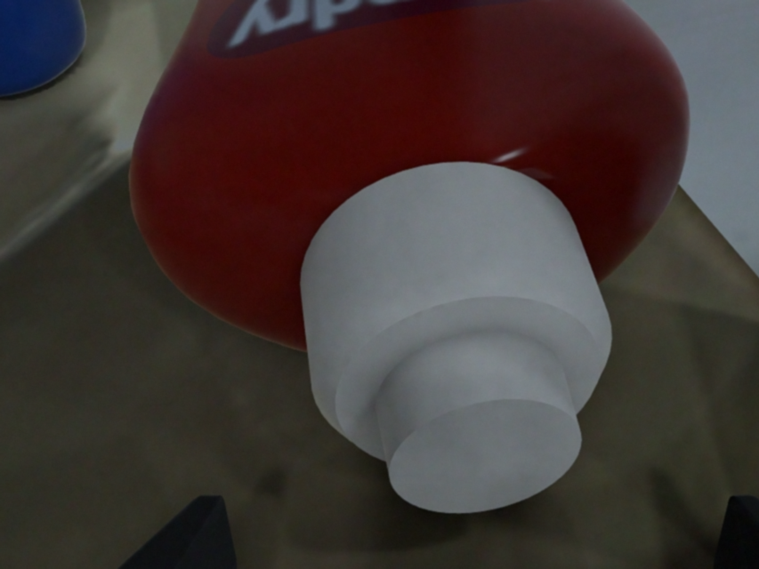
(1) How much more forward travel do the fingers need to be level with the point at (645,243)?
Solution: 8.6 cm forward.
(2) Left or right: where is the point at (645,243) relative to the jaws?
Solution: Right!
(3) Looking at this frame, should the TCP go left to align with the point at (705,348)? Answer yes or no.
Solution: No
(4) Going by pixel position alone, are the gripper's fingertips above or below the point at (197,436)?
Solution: Below.
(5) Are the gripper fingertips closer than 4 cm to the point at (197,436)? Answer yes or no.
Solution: No
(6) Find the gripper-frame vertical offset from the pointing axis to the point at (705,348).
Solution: 1.4 cm down.
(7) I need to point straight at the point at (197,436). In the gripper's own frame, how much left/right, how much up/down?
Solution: 4.9 cm left, then 2.0 cm down.
